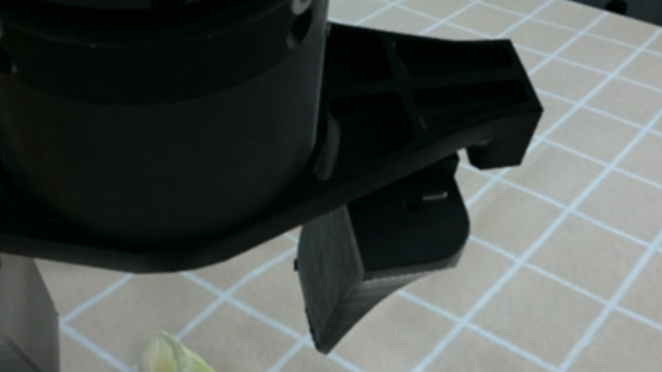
Between the spot at pixel 552,191 and the spot at pixel 42,127, the one closer to the camera is the spot at pixel 42,127.
Measured from the camera, the spot at pixel 246,141 is 12.7 cm away.
In this image, the depth of the spot at pixel 650,370 is roughly 30.3 cm.
Measured from the camera, the spot at pixel 324,360 is 29.8 cm away.
Seen from the camera, the spot at pixel 660,273 lies at a depth of 34.9 cm.
The straight-line distance between the spot at pixel 660,273 and the spot at pixel 552,191 is 6.5 cm.
The spot at pixel 613,248 lies at roughly 36.1 cm from the camera.
Taking depth into account, the spot at pixel 246,141 and the spot at pixel 324,360 are 18.4 cm apart.
